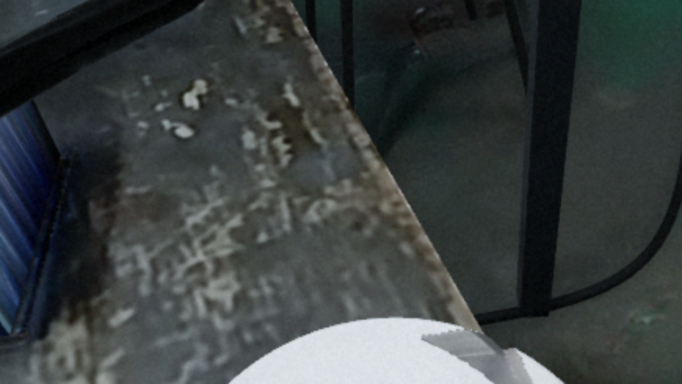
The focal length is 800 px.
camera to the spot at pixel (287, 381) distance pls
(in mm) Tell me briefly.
138 mm, roughly.
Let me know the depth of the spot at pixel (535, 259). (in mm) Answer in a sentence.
It's roughly 1073 mm from the lens.
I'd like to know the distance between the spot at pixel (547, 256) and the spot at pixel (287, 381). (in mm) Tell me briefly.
975 mm
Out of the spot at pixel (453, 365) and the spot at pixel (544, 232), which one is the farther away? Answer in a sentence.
The spot at pixel (544, 232) is deeper.
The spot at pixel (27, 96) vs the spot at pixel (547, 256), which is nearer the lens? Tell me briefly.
Closer: the spot at pixel (27, 96)
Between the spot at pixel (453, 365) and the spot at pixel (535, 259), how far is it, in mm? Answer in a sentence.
They're about 972 mm apart.
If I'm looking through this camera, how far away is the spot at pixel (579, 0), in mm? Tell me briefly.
Maybe 806 mm.
